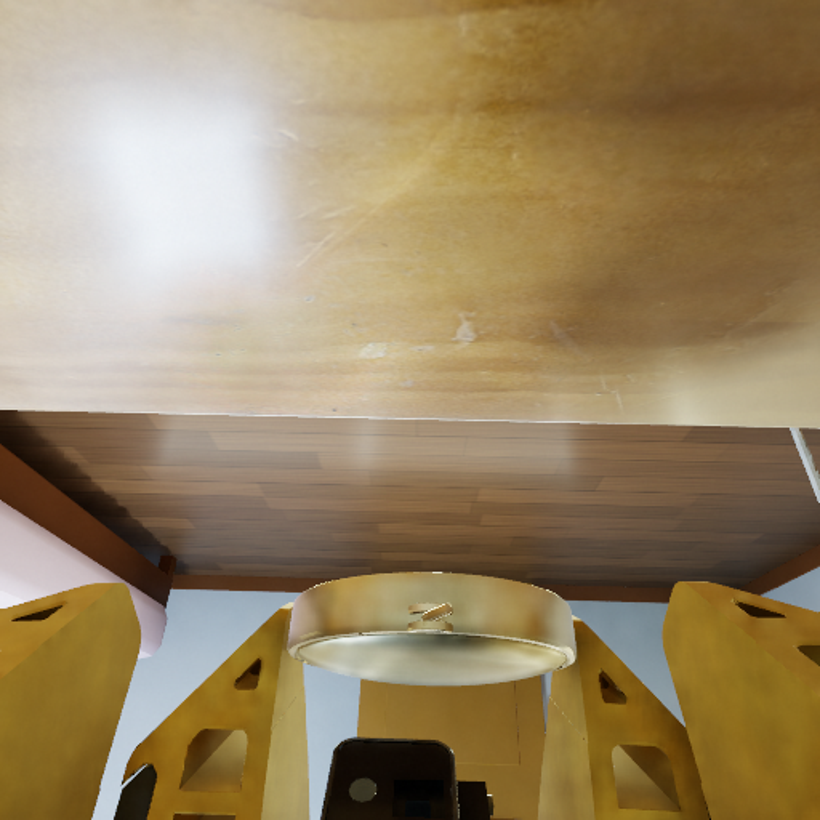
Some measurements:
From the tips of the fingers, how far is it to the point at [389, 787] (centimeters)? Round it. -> 12 cm
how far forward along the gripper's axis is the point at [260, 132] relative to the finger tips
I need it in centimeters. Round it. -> 7 cm
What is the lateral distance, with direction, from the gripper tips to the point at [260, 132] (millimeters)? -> Left: 32 mm
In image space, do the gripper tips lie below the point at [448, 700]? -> No
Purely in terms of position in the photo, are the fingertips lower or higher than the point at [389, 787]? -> Higher
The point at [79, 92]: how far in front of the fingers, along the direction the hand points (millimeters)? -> 70 mm
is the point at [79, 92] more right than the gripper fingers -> No
